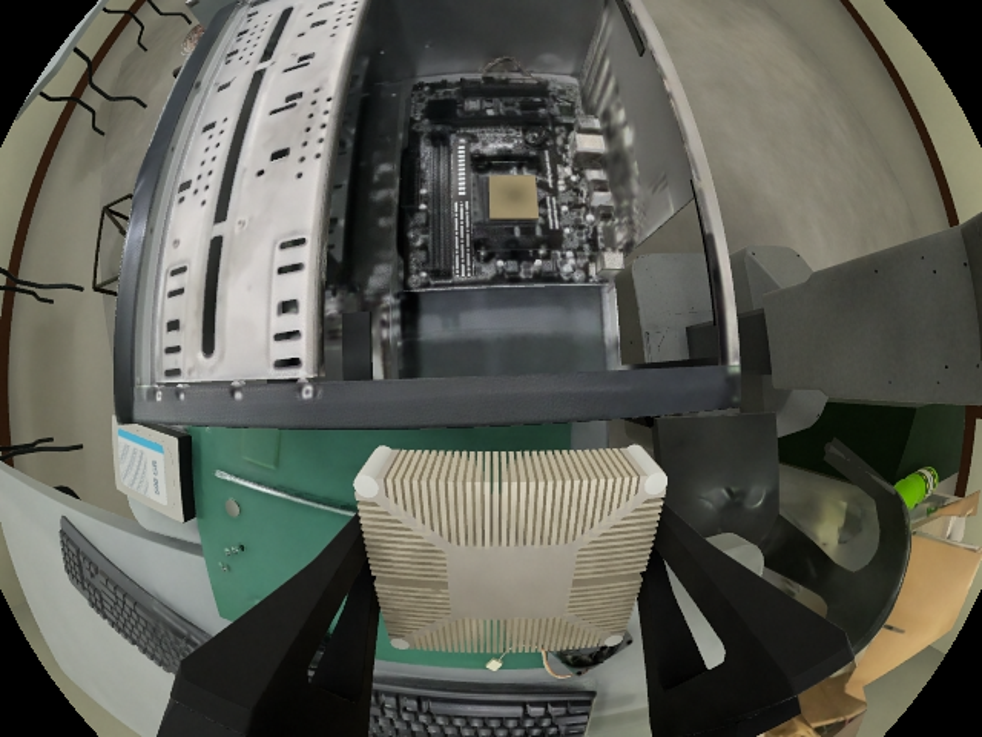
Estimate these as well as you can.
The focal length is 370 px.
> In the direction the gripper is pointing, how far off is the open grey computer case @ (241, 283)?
7.5 cm
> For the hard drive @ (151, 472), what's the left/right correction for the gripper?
left by 39.3 cm
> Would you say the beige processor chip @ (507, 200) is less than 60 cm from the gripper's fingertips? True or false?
true
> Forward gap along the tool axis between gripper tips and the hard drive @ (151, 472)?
11.0 cm
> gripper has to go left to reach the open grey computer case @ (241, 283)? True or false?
true
